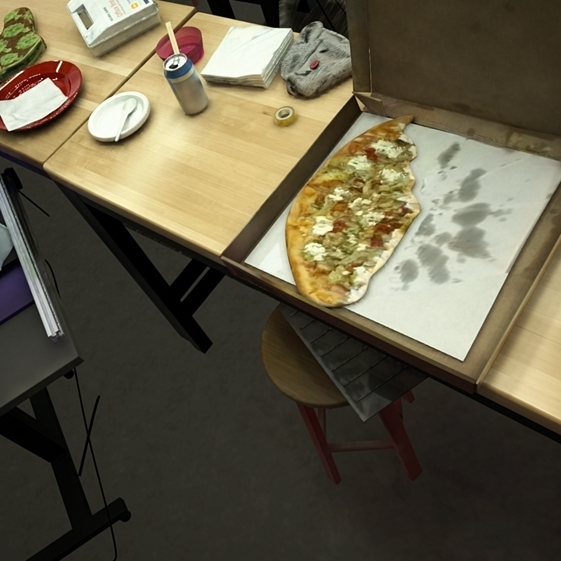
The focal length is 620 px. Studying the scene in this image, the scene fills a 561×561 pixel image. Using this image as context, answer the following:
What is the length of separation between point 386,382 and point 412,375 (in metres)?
0.053

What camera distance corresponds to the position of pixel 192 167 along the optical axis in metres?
1.306

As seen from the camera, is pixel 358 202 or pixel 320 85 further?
pixel 320 85

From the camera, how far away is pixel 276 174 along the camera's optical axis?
48.31 inches

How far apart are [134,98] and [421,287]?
2.840 ft

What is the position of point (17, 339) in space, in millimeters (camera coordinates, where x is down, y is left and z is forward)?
(131, 579, 1364)

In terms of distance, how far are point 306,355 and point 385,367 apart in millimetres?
187

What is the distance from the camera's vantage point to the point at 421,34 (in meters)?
1.101

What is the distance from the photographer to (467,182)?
1078mm

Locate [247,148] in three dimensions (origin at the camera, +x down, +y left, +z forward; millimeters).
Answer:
(-273, 69, 1291)

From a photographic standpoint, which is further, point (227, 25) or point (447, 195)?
point (227, 25)

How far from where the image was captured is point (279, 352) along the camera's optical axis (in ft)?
4.494

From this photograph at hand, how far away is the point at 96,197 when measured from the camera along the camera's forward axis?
1.352 m

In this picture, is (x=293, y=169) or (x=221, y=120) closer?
(x=293, y=169)

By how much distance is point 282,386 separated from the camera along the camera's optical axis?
132.1 centimetres

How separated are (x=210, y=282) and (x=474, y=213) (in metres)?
1.172

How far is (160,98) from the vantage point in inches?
58.02
